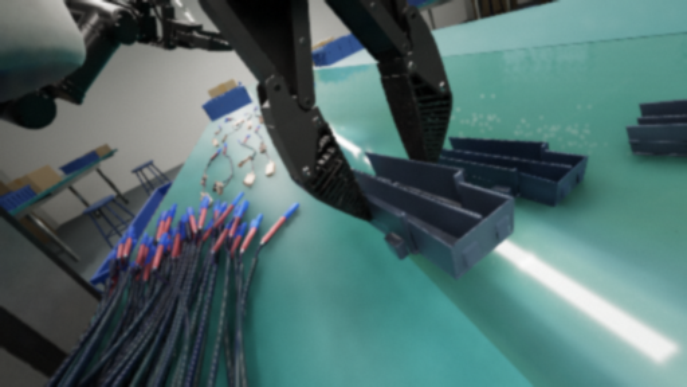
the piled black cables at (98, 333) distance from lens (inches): 9.6
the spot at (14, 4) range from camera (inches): 10.6
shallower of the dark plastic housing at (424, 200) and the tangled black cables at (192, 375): dark plastic housing
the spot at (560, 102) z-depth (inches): 13.8
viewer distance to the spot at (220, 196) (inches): 22.1
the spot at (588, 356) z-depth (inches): 5.6
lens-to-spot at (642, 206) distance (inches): 7.7
